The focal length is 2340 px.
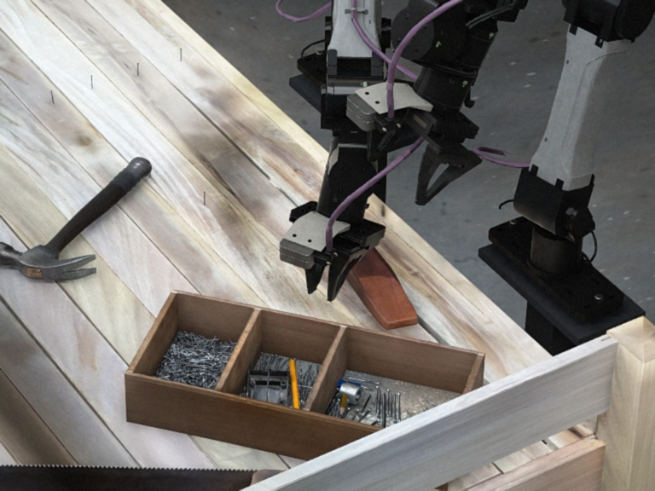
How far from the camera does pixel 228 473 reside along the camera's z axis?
102.96 inches

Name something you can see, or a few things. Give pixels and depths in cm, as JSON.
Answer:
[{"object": "reddish brown wooden block", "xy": [362, 278], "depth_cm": 288.3}, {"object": "brown wooden compartmented box", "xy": [402, 375], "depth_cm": 275.0}]

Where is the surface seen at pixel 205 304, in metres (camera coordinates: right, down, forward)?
(-0.145, 0.070, 2.772)

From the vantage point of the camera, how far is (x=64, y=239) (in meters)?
2.936

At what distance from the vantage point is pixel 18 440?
8.758ft

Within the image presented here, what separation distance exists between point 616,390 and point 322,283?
450mm

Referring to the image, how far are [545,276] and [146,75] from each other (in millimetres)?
716

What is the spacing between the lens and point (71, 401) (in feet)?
8.936

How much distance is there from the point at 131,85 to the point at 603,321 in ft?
2.602

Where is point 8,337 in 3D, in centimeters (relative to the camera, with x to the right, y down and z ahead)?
(-38.4, 11.0, 281.5)

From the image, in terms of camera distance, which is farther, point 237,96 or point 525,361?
point 237,96

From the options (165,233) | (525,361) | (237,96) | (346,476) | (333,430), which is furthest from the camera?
(237,96)

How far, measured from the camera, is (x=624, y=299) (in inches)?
113.81

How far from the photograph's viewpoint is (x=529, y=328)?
297.0 centimetres

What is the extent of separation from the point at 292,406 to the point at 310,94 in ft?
2.177

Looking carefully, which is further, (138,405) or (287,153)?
(287,153)

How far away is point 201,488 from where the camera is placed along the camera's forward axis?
2.596m

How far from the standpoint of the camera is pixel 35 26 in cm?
337.2
